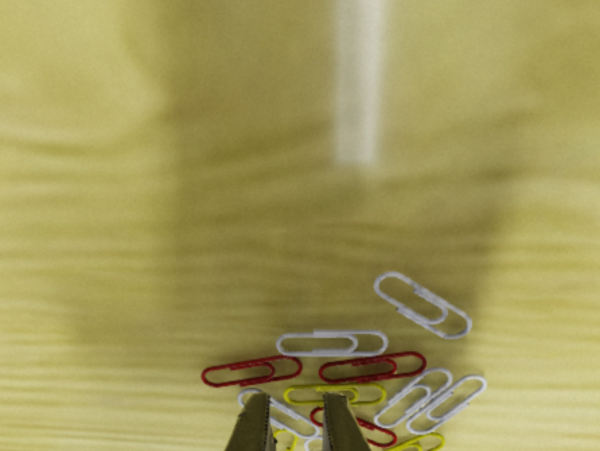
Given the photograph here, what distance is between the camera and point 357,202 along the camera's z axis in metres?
0.09

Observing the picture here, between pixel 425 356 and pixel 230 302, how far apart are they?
0.05 meters

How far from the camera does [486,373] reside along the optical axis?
114 millimetres

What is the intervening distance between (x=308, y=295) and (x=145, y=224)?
4.2 centimetres

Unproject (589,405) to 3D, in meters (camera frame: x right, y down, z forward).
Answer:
(0.081, 0.050, 0.119)

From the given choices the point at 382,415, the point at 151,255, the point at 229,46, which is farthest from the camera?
the point at 382,415

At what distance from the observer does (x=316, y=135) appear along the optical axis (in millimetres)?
82

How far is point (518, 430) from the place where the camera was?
0.411 ft

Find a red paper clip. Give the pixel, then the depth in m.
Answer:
(297,361), 0.110 m

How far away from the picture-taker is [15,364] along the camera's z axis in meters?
0.12

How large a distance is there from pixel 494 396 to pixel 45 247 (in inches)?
4.87

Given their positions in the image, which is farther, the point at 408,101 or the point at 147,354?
the point at 147,354

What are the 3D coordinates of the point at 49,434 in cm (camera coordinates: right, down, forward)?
(-8.1, 6.7, 13.3)

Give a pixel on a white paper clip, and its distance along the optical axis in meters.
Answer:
(300,416), 0.121 meters

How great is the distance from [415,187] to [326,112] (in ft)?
0.08

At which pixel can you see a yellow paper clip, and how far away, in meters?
[437,447], 0.127 meters

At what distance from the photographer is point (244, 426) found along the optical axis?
0.270 ft

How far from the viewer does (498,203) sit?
8.9cm

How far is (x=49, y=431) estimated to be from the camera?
13.2 cm

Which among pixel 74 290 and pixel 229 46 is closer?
pixel 229 46
